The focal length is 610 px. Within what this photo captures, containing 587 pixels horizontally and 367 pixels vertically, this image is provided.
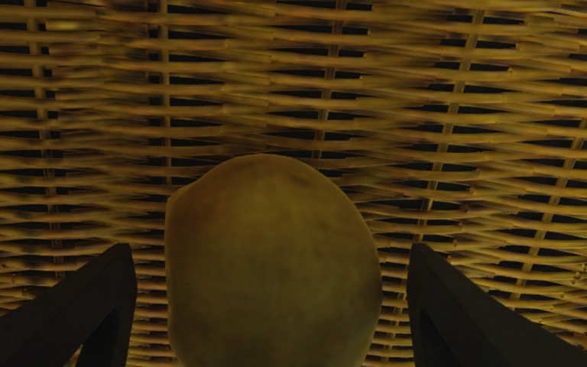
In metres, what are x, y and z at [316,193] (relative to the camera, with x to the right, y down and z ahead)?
(0.005, 0.002, 0.121)

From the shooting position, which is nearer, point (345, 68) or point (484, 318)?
point (484, 318)

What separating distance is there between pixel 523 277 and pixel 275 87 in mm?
94

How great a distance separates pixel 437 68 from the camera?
5.66 inches

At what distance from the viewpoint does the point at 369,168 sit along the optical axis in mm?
159

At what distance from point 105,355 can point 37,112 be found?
2.38 inches

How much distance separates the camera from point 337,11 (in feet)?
0.44

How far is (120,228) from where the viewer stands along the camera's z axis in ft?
0.54

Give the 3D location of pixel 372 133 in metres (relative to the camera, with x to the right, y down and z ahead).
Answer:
(0.020, -0.013, 0.153)

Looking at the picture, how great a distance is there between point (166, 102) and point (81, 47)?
22 millimetres

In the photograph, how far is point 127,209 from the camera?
0.522 ft

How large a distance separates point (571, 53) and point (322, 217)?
7.7cm

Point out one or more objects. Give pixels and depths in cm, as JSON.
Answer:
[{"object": "wicker basket", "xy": [86, 96], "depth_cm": 14.2}]

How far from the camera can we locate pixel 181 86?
0.14 metres

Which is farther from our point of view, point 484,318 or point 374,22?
point 374,22

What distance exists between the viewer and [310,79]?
142 mm

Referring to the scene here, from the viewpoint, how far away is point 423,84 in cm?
14.8

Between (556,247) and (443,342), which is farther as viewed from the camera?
(556,247)
